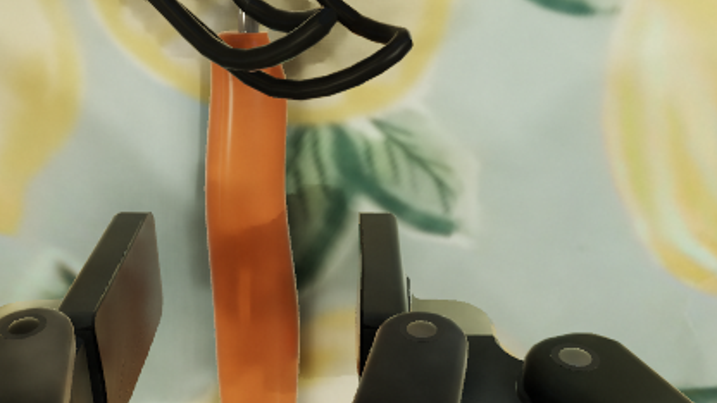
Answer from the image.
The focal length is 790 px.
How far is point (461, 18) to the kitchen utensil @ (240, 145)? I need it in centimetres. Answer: roughly 5 cm
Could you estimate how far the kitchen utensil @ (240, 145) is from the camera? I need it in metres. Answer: Somewhere near 0.15 m.
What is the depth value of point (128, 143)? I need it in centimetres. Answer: I'd say 16 cm.
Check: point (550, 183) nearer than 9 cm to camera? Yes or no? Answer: no
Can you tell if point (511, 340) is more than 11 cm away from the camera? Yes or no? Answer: yes
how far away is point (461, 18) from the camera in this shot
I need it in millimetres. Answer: It's roughly 155 mm from the lens.
